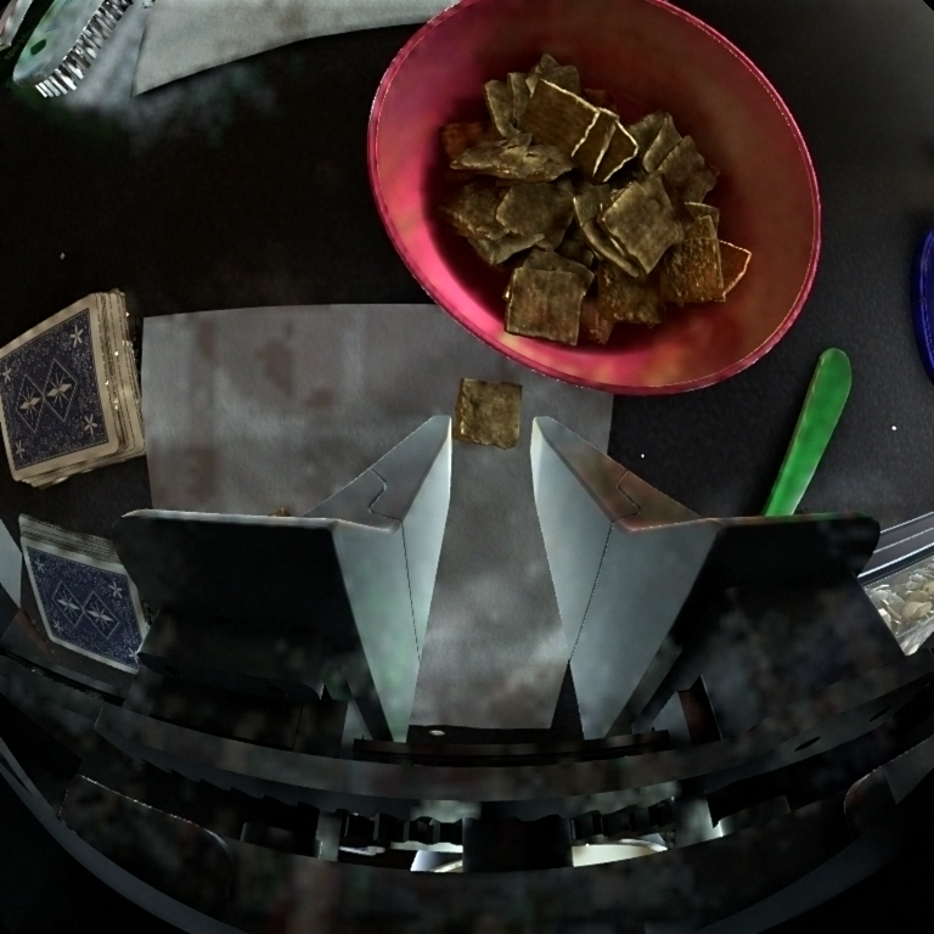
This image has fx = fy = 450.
- Which of the spot at (422, 231) and the cereal square at (483, 404) is closer to the fingertips of the robot arm?
- Of the cereal square at (483, 404) and the spot at (422, 231), the fingertips are closer to the cereal square at (483, 404).
- Which of the spot at (386, 166) and the spot at (437, 281) is closer to the fingertips of the robot arm?
- Of the spot at (437, 281) and the spot at (386, 166), the fingertips are closer to the spot at (437, 281).
